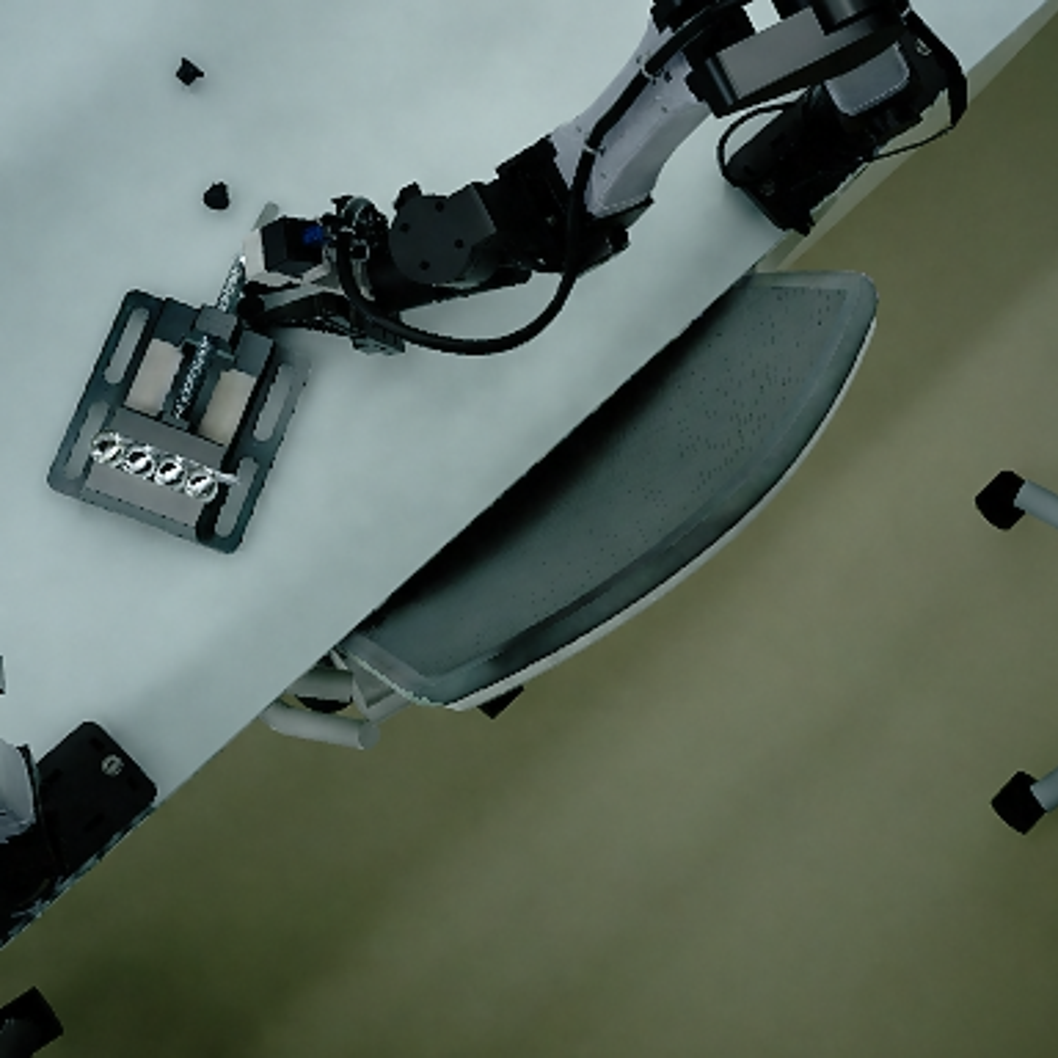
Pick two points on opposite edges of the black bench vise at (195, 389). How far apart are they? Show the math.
Physical span ≈ 13.4 cm
Edges: (101, 351), (286, 426)
Span in the image = √((286 − 101)² + (426 − 351)²) = 200 px
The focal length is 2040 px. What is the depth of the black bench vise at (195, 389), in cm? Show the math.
Distance from the camera = focal length × physical span ÷ span in the image = 2040 × 13.4 ÷ 200 = 136.7 cm
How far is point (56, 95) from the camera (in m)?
1.438
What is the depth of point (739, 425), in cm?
140.8
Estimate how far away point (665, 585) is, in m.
1.345
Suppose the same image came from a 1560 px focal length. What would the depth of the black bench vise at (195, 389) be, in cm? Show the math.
Distance from the camera = focal length × physical span ÷ span in the image = 1560 × 13.4 ÷ 200 = 104.5 cm
